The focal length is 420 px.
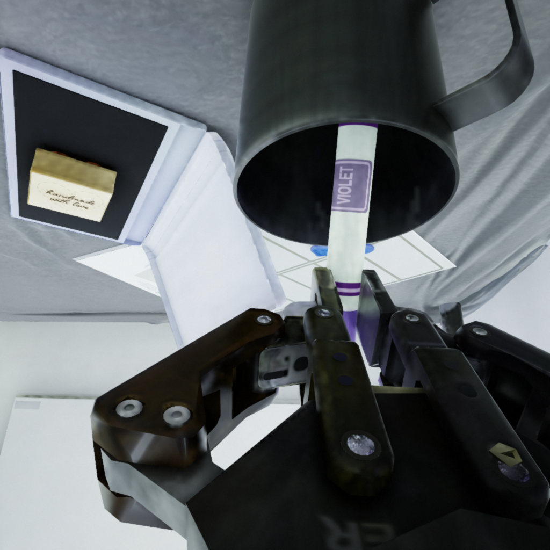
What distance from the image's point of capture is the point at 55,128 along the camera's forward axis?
0.883ft

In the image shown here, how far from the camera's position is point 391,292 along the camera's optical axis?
1.794ft

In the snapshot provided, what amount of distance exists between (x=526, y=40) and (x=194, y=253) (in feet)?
0.890

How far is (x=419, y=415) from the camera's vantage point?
92 mm

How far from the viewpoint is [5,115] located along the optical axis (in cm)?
26.2

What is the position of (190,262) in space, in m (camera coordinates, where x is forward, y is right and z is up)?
(0.361, -0.072, 0.011)

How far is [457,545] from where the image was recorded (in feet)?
0.128

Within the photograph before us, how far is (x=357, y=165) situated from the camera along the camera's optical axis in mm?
156

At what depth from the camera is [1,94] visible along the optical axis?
248 mm

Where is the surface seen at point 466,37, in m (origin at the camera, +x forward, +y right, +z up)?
(0.210, 0.096, 0.118)

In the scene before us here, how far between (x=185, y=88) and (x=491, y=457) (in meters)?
0.241

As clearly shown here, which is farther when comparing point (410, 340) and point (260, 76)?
point (260, 76)

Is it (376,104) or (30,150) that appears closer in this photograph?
(376,104)

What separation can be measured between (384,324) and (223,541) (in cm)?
8.8

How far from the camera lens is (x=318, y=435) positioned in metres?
0.083

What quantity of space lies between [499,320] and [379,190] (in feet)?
1.867

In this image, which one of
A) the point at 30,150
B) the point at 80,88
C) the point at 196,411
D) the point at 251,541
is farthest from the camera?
the point at 30,150
